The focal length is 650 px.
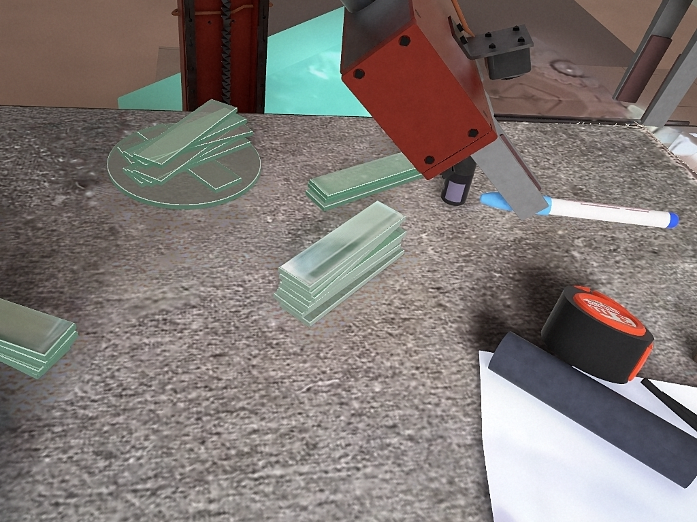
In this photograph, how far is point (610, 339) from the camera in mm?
423

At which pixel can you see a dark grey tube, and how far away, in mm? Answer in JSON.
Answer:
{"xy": [574, 385], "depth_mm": 423}

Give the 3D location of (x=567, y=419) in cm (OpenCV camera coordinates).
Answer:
(14.8, 10.7, 43.7)

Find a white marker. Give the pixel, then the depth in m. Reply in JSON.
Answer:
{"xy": [586, 210], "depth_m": 0.443}

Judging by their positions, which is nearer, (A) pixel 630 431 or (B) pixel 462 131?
(B) pixel 462 131

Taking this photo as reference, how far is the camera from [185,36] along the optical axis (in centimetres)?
102.4

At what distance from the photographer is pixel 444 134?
0.320 m

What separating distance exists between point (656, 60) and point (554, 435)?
0.299 m

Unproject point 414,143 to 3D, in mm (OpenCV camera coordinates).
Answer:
(33, -59, 323)

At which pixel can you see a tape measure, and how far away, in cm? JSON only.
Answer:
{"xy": [580, 319], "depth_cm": 43.1}

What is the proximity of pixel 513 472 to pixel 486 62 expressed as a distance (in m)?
0.248

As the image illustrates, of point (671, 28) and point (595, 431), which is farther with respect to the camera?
point (671, 28)

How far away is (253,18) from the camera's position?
1.069 meters

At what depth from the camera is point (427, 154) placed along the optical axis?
0.327 meters

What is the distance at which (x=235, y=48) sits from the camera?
1.104 metres

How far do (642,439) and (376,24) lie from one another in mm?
296

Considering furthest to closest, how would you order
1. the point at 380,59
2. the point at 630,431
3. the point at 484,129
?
the point at 630,431
the point at 484,129
the point at 380,59

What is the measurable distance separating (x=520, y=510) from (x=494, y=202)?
0.196 m

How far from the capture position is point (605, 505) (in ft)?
1.285

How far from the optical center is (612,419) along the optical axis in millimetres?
411
